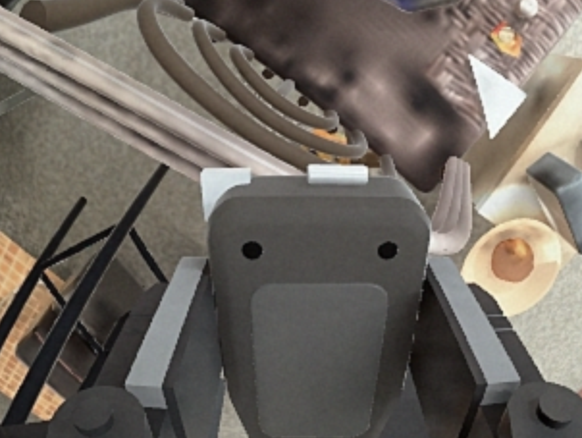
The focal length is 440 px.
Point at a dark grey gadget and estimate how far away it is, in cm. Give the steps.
Pixel: (280, 261)
Endpoints: (216, 314), (419, 307)
Apparent size = √((419 − 216)² + (314 − 307)²) = 203 px
Real size ≈ 3.6 cm
Distance = focal length × real size ÷ apparent size = 440 × 3.6 ÷ 203 = 7.8 cm
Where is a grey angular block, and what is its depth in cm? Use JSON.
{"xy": [565, 199], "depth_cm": 55.4}
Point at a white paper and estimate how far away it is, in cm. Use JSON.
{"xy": [498, 103], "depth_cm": 44.9}
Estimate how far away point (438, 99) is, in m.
0.457
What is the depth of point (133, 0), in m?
0.288
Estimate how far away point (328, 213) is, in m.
0.068
